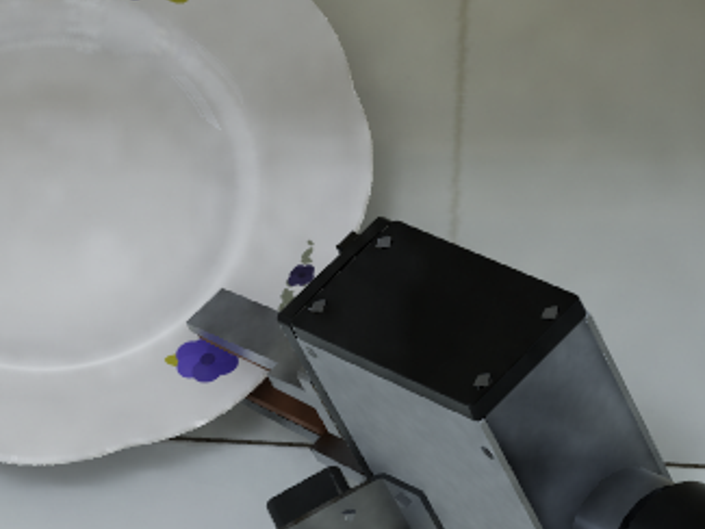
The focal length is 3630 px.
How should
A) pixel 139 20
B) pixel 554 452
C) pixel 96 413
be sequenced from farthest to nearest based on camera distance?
pixel 139 20 → pixel 96 413 → pixel 554 452

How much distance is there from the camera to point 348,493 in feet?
3.332

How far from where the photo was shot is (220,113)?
3.792 feet

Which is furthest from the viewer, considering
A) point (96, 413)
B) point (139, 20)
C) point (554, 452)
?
point (139, 20)

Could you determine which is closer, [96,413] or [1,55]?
[96,413]

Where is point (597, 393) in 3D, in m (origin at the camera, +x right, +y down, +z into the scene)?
(0.065, 0.034, 0.961)

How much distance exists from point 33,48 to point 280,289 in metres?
0.126

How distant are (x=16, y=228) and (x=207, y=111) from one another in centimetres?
7.2

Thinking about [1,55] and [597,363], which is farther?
[1,55]

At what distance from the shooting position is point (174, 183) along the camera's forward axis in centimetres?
115.2

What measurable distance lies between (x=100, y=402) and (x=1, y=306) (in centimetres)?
5.6

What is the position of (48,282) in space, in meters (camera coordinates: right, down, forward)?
(-0.095, 0.006, 1.135)

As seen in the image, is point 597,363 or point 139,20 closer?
point 597,363

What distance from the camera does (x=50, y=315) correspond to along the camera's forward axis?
3.709 ft

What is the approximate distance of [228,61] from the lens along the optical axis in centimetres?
115.3

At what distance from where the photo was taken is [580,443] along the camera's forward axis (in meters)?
0.962

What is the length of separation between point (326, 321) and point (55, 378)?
15.0cm

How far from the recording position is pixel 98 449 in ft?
3.547

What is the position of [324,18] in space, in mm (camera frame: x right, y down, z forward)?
(-9, -78, 1149)

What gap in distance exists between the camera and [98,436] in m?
1.085

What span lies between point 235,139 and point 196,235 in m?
0.034

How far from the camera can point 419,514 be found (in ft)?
3.324

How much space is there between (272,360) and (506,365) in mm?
141
